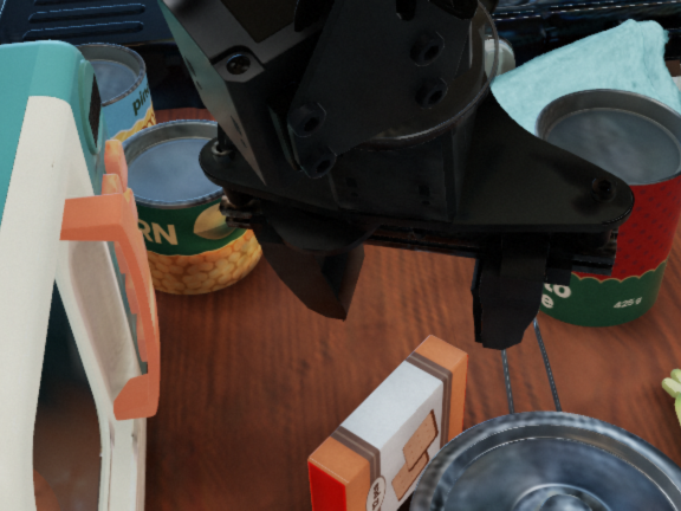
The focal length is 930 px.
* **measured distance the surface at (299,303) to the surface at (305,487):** 102 millimeters
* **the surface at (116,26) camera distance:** 554 millimeters
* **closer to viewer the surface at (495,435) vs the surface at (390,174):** The surface at (390,174)
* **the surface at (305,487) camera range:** 357 millimeters
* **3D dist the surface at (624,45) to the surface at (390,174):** 381 millimeters
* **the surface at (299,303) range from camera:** 434 millimeters
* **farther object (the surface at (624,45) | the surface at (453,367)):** The surface at (624,45)
